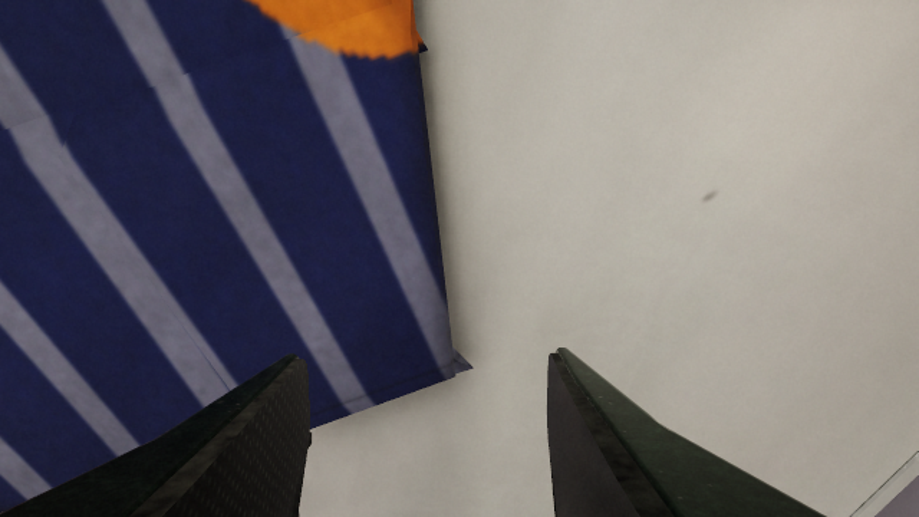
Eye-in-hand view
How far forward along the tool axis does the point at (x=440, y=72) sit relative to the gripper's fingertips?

0.041 m

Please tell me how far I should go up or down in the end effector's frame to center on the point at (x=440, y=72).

Up by 0.059 m

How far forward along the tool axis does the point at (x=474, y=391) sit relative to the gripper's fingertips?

0.074 m

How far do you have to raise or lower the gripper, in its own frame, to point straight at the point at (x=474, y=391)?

Down by 0.020 m

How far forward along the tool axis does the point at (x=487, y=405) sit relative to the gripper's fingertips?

0.077 m

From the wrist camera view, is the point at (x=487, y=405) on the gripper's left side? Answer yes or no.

No

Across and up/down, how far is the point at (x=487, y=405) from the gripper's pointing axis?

Right by 0.012 m; down by 0.026 m

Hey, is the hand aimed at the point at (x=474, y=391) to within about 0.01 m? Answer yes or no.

No

